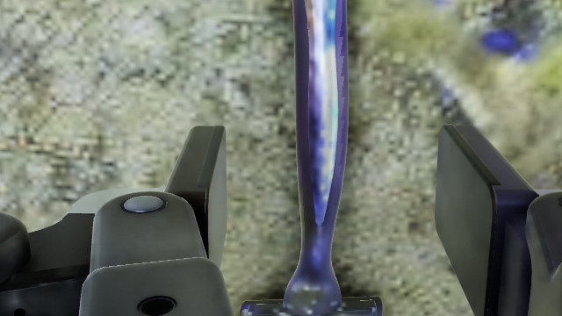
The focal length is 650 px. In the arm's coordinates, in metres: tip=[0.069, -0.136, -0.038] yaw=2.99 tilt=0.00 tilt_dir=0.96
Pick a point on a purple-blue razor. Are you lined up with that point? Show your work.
Purple-blue razor: pixel (327, 142)
Going straight down, the gripper lands at: (324, 144)
Offset right in the image ≈ 0.001 m
Offset up in the image ≈ 0.000 m
Image right, in the arm's axes = (cos(yaw), sin(yaw)) = (cos(2.99), sin(2.99)) = (-0.989, 0.151)
Image up, in the arm's axes = (-sin(yaw), cos(yaw)) = (-0.151, -0.989)
Move = offset right × image right + offset up × image up = 0.001 × (-0.989, 0.151) + 0.000 × (-0.151, -0.989) = (-0.001, 0.000) m
Goal = tip + move = (0.069, -0.136) + (-0.001, 0.000) = (0.068, -0.136) m
Length of the move = √((-0.001)² + 0.000²) = 0.001 m
Lined up (within 0.02 m)? 0.001 < 0.02, so yes
